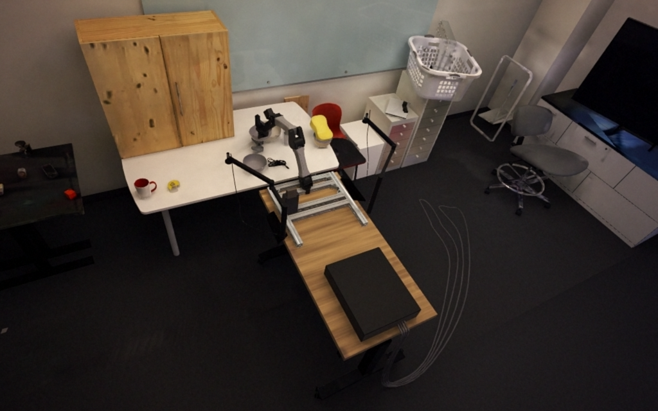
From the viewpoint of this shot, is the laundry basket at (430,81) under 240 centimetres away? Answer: no
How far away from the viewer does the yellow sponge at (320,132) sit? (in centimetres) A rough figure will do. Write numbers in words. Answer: two hundred ninety-two centimetres
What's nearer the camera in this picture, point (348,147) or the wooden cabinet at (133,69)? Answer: the wooden cabinet at (133,69)
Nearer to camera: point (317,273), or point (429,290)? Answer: point (317,273)
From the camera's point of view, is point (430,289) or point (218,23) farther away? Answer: point (430,289)
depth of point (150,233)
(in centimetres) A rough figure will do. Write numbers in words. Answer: three hundred ten centimetres
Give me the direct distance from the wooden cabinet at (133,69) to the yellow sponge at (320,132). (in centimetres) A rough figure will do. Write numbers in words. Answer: one hundred thirty-one centimetres
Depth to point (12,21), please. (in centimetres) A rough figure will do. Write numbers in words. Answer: two hundred thirteen centimetres
